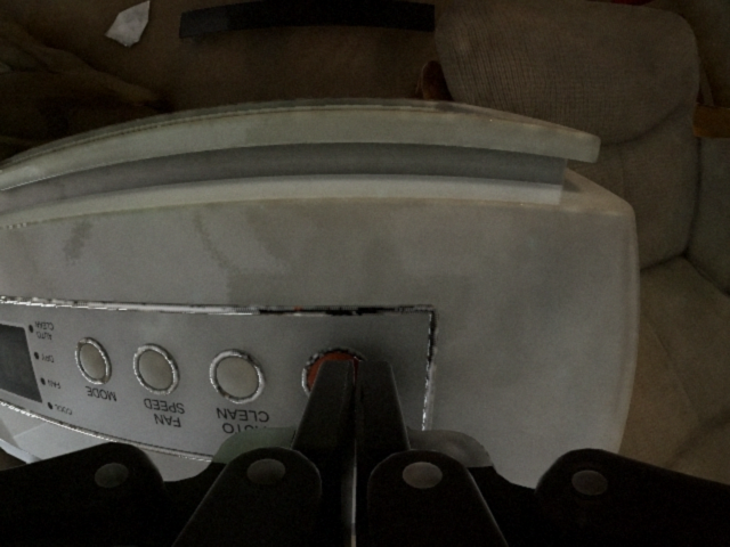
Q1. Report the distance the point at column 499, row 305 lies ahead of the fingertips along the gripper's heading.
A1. 0.3 in.

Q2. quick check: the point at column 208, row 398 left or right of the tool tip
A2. Left.

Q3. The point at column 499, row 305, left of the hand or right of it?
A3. Right.

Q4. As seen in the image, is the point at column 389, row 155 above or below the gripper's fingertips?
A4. Above.

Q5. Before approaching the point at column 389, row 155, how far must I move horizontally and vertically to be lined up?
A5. 0.4 in right and 2.4 in up.

